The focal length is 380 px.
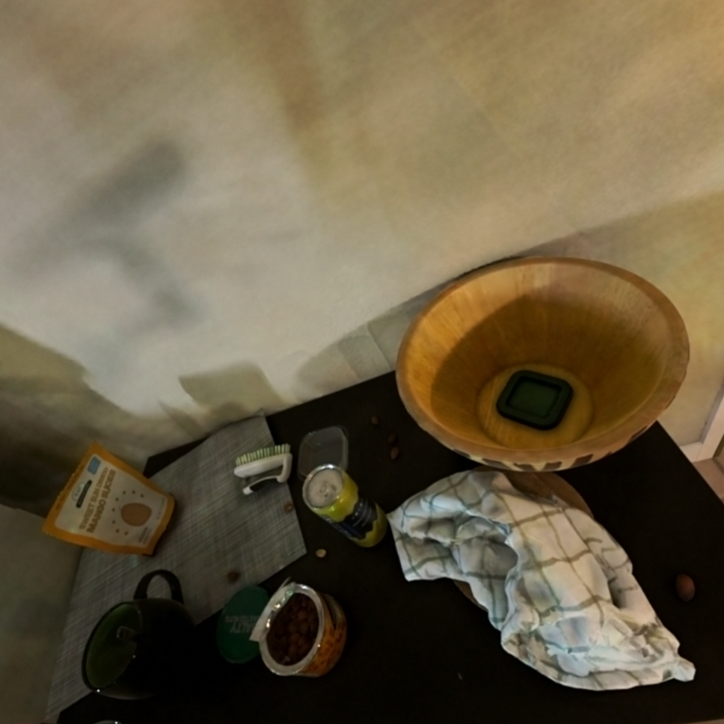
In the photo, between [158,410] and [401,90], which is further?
[158,410]

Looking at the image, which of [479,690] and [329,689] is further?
[329,689]

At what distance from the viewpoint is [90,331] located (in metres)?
0.606

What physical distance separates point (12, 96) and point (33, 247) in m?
0.180

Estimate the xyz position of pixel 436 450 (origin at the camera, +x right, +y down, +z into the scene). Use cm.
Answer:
(11.3, 13.4, 57.5)

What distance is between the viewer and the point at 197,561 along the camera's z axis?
619 millimetres

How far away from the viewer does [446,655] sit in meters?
0.414

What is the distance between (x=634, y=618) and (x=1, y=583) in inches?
35.44

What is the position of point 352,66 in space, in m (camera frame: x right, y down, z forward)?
(-0.009, -0.302, 0.390)

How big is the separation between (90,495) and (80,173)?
18.25 inches

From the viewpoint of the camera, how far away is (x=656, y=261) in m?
0.584

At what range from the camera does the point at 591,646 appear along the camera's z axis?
340 mm

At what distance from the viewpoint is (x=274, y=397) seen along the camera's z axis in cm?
75.0

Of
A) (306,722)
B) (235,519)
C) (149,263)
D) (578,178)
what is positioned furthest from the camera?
(235,519)

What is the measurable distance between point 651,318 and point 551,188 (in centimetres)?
20.7

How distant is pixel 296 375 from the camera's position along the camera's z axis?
0.711m

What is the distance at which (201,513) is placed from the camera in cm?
67.9
